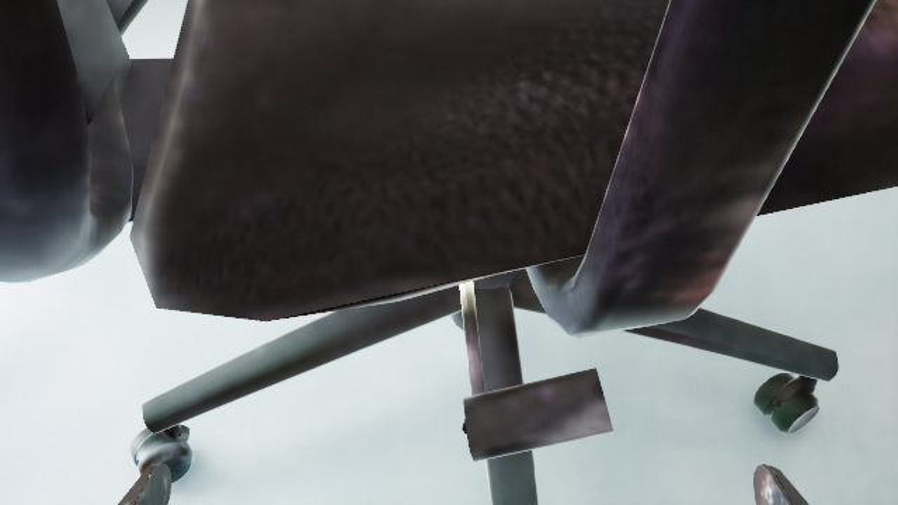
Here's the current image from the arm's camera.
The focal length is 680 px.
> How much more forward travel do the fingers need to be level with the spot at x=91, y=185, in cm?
23.0 centimeters
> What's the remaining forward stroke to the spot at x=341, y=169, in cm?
17.7 centimeters
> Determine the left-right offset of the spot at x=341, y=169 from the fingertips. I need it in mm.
49 millimeters to the left
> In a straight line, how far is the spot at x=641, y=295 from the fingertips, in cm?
16.4 centimeters
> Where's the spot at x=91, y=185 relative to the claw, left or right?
Left
